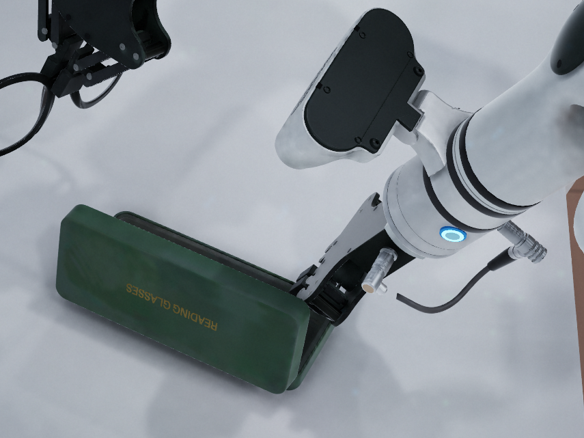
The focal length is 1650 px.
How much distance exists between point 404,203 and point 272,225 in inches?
8.37

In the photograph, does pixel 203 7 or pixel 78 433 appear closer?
pixel 78 433

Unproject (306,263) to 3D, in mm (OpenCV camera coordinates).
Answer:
(9, 29, 1071)

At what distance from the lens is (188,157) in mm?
1123

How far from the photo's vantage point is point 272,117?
114.7 centimetres

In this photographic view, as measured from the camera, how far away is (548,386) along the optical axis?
102.0cm

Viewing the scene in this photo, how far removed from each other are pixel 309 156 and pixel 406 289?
9.99 inches

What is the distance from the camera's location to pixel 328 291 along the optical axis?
0.969 meters

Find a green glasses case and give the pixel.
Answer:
[96,257]

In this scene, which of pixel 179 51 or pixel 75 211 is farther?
pixel 179 51

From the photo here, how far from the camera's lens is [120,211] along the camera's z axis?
1092mm

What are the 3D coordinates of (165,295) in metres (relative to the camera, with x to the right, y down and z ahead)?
(-0.075, 0.045, 0.982)

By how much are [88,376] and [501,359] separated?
0.842ft

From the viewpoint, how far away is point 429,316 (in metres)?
1.049

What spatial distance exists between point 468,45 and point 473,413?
12.19 inches

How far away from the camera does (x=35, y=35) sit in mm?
1188

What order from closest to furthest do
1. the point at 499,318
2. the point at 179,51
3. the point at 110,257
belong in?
1. the point at 110,257
2. the point at 499,318
3. the point at 179,51

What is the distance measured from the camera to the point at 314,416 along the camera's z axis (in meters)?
1.001
